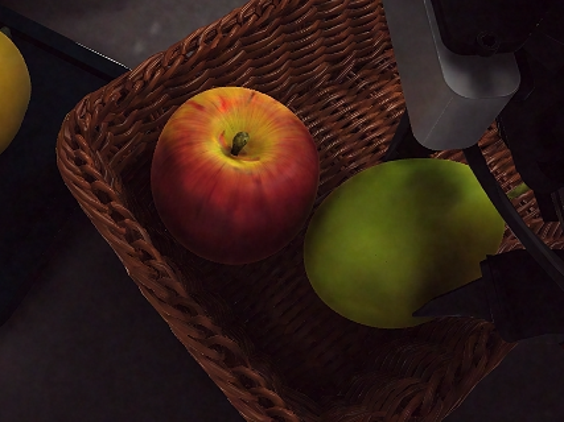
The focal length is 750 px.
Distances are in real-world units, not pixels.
Operator: How far from point [464, 290] is point [352, 323]? Reply in plain English.
Robot: They're about 0.093 m apart.
Operator: What's the range from the camera to point [501, 354]? Reply in plain English.
Robot: Roughly 0.296 m from the viewpoint.
Operator: Using depth, how far is point [501, 354] from point [81, 124]? Reply in plain English.
Robot: Straight line: 0.195 m.
Operator: Tell me by how much point [81, 124] is farther from the camera than point [464, 290]. Reply in plain English.
Robot: Depth difference is 0.046 m.
Operator: please estimate depth for point [346, 354]
Reply in plain English.
Robot: About 0.339 m.
